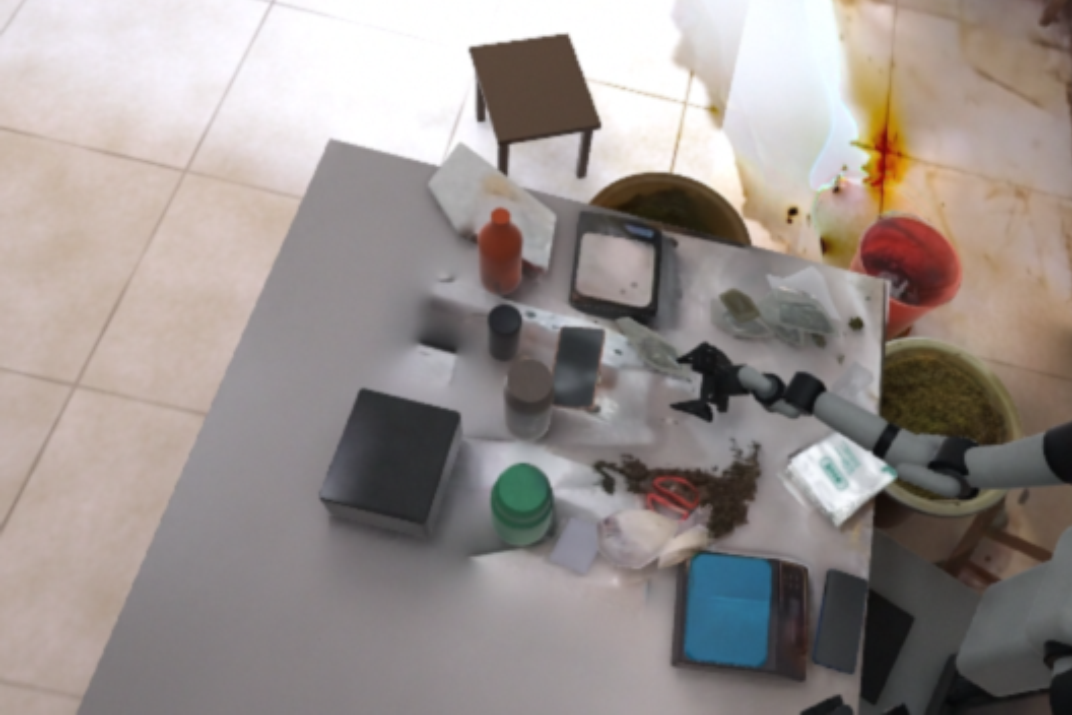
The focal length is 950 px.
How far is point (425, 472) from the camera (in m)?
1.58
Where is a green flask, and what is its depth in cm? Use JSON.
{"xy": [510, 516], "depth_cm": 153.3}
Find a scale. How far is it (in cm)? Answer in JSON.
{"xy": [620, 230], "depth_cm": 195.5}
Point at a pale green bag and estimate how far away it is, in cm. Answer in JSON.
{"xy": [648, 346], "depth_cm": 184.2}
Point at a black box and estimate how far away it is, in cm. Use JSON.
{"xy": [407, 468], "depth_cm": 158.2}
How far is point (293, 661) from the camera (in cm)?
152.5
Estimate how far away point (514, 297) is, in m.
1.88
